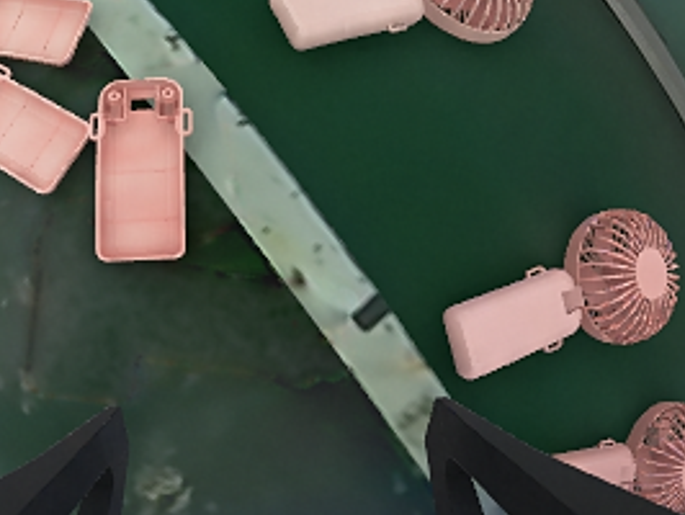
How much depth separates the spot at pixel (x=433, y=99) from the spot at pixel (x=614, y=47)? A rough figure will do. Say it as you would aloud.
three inches

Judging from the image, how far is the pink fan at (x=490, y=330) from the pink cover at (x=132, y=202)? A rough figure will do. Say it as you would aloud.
eight inches

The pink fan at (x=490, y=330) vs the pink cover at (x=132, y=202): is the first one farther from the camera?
yes

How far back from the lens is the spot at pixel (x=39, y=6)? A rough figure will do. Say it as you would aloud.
nine inches

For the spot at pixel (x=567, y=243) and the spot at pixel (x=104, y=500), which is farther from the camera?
the spot at pixel (x=567, y=243)

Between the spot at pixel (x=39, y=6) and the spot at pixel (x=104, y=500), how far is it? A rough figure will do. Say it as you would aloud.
ten inches

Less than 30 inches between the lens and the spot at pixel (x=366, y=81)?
yes

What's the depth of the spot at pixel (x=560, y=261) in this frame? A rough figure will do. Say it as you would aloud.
twelve inches

